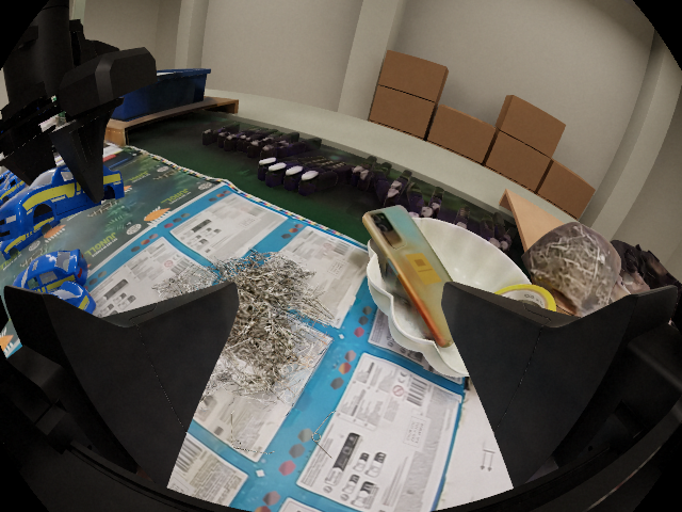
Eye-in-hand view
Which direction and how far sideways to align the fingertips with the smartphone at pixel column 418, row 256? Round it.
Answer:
right by 0.08 m
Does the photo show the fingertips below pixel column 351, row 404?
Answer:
no
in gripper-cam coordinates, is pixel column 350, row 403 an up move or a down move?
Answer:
down
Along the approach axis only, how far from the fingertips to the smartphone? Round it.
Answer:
0.18 m
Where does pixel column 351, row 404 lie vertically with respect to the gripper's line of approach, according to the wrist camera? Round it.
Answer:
down by 0.13 m
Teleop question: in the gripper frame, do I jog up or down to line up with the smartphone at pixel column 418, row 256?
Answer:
down
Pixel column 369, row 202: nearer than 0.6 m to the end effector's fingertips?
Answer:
yes
